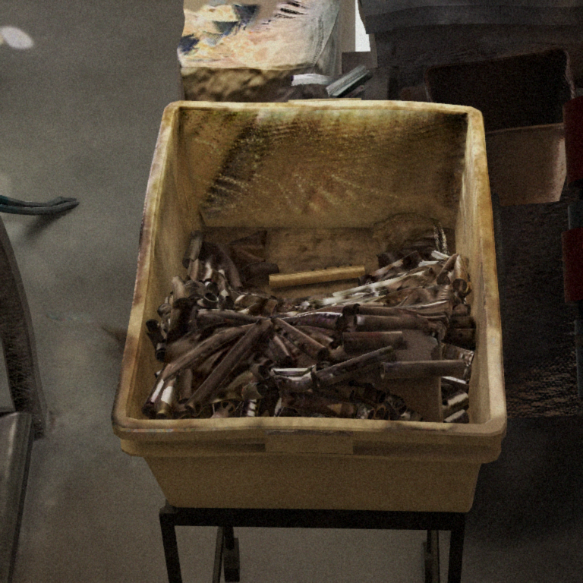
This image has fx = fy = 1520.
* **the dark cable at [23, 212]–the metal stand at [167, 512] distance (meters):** 1.3
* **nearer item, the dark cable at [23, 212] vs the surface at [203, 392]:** surface at [203, 392]
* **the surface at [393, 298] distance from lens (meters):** 1.5
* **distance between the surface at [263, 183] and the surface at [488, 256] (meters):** 0.3
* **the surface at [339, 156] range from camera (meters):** 1.7
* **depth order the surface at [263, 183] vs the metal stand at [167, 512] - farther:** surface at [263, 183]
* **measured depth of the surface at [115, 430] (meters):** 1.3
